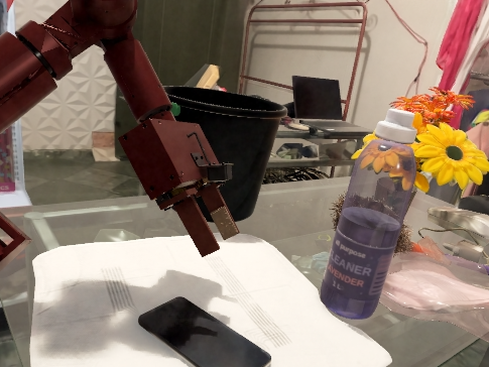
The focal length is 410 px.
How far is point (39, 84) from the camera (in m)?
0.40
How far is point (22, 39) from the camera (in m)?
0.42
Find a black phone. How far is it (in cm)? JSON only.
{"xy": [186, 328], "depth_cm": 45.7}
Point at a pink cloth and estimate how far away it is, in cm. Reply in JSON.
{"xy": [448, 284], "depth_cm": 60.5}
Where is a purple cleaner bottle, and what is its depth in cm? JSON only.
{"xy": [350, 265], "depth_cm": 51.2}
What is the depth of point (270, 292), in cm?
56.8
